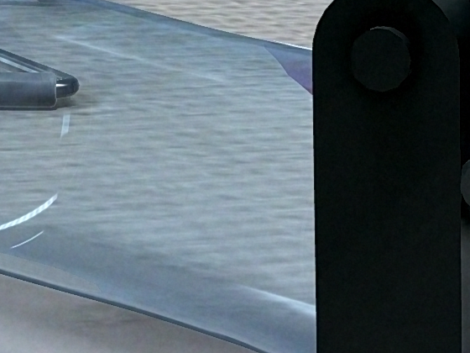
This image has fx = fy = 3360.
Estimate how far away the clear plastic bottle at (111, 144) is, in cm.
64.4
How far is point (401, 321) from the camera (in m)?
0.265
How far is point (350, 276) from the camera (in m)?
0.266
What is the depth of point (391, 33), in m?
0.260
